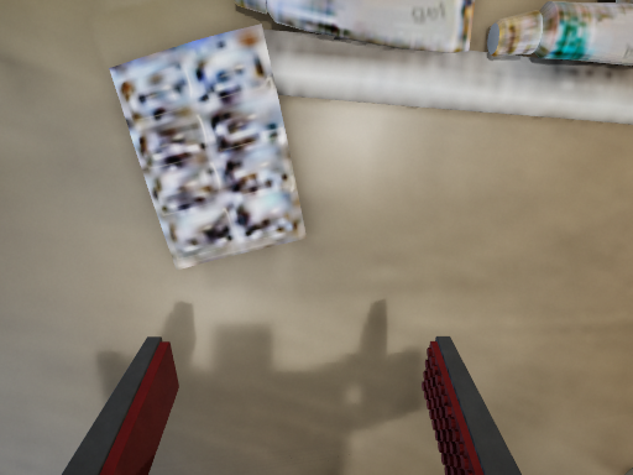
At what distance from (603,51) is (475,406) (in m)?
0.164

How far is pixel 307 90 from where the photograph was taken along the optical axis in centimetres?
19.9

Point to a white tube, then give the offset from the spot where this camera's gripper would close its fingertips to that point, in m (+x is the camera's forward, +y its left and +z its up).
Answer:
[574,38], offset (0.022, -0.114, 0.120)

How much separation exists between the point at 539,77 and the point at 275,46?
0.393ft

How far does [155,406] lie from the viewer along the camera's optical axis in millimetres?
132

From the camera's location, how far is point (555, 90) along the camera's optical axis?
200 mm

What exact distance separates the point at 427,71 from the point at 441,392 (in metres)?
0.138

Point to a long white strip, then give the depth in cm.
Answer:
[575,94], 20.0 cm

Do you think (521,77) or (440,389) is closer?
(440,389)

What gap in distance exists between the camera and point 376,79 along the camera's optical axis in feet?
0.647

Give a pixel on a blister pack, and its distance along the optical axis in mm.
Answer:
(205, 175), 203 mm

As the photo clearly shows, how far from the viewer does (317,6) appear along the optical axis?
182mm

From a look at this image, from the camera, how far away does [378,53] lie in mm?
196

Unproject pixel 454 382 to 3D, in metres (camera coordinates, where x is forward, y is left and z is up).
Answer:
(0.128, -0.040, -0.042)

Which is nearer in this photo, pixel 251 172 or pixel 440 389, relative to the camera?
pixel 440 389

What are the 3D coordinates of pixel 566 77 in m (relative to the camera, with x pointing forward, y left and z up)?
(0.199, -0.113, 0.072)

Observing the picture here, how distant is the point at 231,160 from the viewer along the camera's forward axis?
0.662 ft

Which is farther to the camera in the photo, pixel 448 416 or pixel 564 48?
pixel 564 48

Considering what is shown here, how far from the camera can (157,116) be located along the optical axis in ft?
0.653

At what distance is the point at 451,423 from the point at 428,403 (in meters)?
0.025
